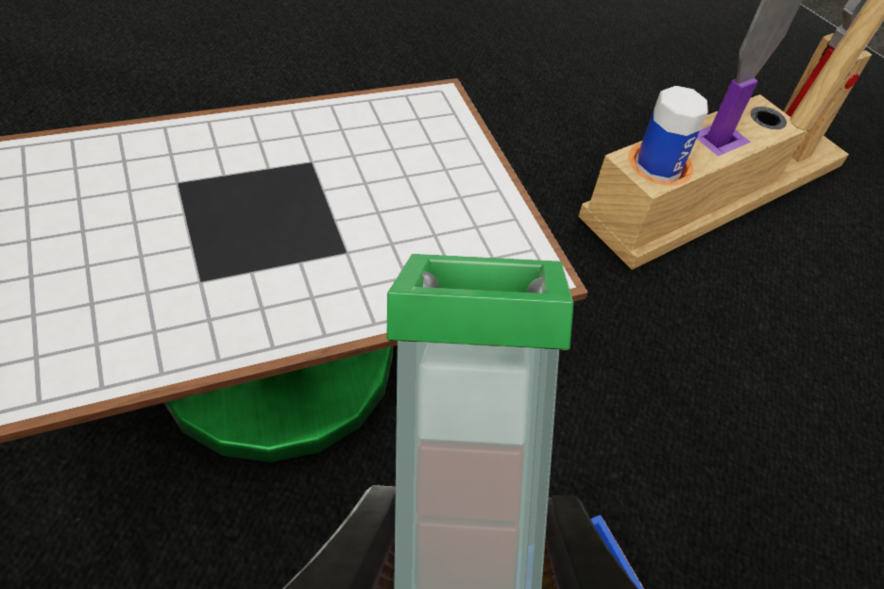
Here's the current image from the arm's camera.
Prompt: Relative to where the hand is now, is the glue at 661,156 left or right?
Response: Pretty sure it's right.

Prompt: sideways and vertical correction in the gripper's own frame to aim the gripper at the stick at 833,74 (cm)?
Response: Aligning the claw with the stick at 833,74 in the gripper's own frame takes 15.3 cm to the right and 7.0 cm up.

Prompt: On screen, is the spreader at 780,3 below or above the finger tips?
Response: In the image, the spreader at 780,3 is above the finger tips.

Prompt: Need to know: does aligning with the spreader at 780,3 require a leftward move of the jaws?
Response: Nope.

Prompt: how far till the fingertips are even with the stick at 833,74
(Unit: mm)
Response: It's 259 mm.

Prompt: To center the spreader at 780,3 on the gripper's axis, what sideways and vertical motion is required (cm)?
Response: Go 13.4 cm to the right and 10.2 cm up.

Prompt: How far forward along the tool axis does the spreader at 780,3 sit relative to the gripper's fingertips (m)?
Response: Close to 0.285 m.

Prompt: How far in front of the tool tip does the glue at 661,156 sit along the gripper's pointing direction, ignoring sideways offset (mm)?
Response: 288 mm forward.

